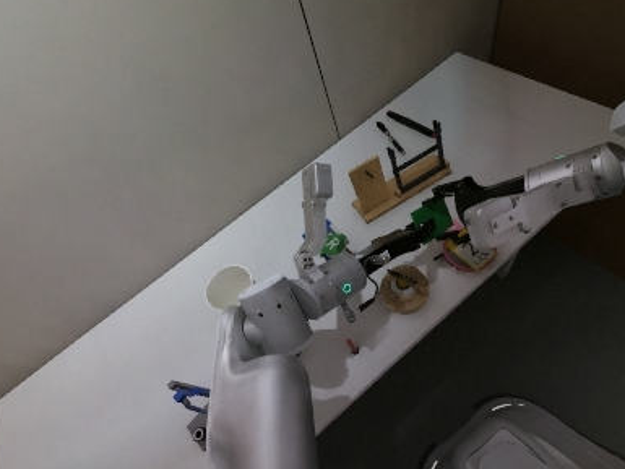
In camera coordinates, the stand at (392, 193) has a depth of seven hundred three millimetres.
The distance from the camera to the spot at pixel (104, 330) comes out to seven hundred forty-nine millimetres.
The camera is separated from the spot at pixel (606, 263) by one thousand one hundred twenty-five millimetres.
